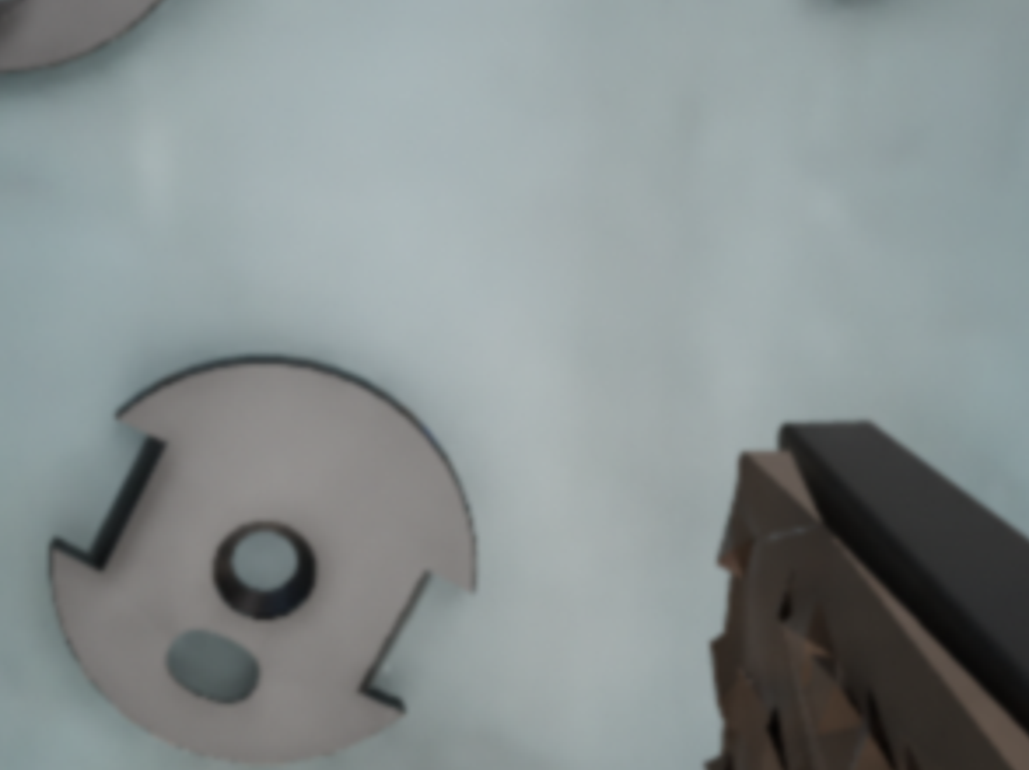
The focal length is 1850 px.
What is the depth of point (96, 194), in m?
0.101
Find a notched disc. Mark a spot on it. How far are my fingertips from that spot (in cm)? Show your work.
Where the fingertips would meet: at (317, 717), depth ≈ 8.3 cm
Notched disc: at (379, 561), depth ≈ 10.6 cm
Forward = object depth - fingertip depth = 10.6 - 8.3 = 2.3 cm
Right of the fingertips ≈ 0.3 cm
Down from the fingertips ≈ -0.7 cm
Distance = sqrt(forward^2 + right^2 + down^2) = sqrt(2.3^2 + 0.3^2 + (-0.7)^2) = 2.4 cm
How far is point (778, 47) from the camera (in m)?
0.100
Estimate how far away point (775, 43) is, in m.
0.100
